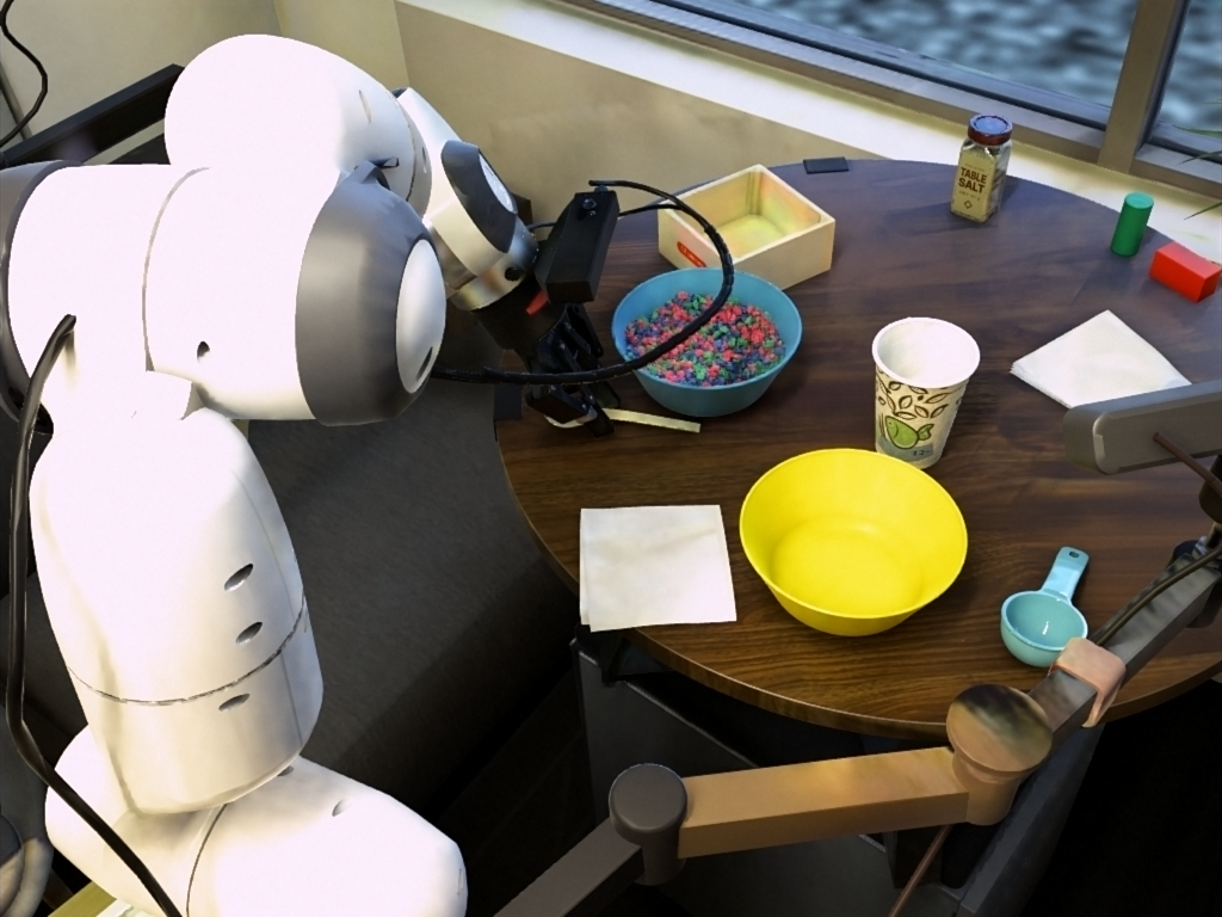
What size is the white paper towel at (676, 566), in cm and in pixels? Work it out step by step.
True span ≈ 12.4 cm
Endpoints: (580, 570), (729, 564)
Span in the image = √((729 - 580)² + (570 - 564)²) = 149 px
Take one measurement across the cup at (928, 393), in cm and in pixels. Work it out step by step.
True span ≈ 7.5 cm
Endpoints: (876, 372), (958, 406)
Span in the image = √((958 - 876)² + (406 - 372)²) = 89 px
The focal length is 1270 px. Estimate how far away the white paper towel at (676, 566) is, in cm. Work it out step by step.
Distance = focal length × true span / span in the image = 1270 × 12.4 / 149 = 105.7 cm
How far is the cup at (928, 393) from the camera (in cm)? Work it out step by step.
Distance = focal length × true span / span in the image = 1270 × 7.5 / 89 = 107.0 cm
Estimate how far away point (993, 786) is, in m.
0.55
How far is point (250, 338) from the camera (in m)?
0.52
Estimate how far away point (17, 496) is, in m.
0.50
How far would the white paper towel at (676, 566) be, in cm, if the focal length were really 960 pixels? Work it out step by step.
Distance = focal length × true span / span in the image = 960 × 12.4 / 149 = 79.9 cm
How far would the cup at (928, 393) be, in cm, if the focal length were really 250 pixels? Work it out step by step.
Distance = focal length × true span / span in the image = 250 × 7.5 / 89 = 21.1 cm
